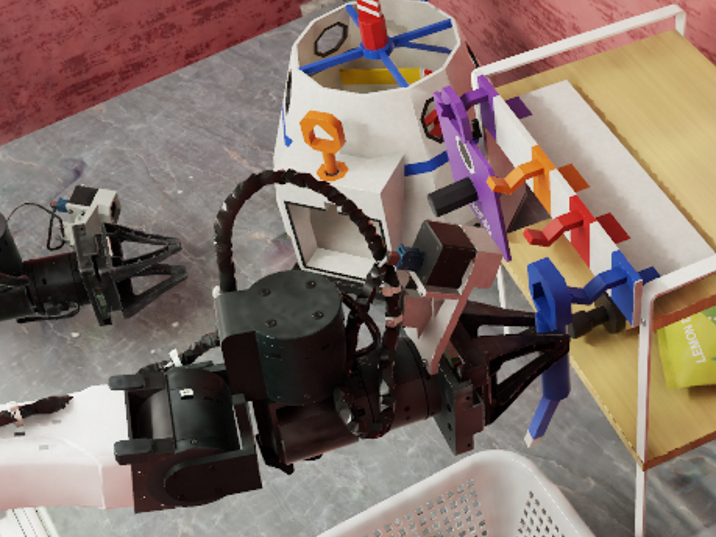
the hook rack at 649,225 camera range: 30 inches
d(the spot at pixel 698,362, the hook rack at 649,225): 6 inches
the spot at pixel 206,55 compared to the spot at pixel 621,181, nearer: the spot at pixel 621,181
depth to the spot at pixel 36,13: 60 inches
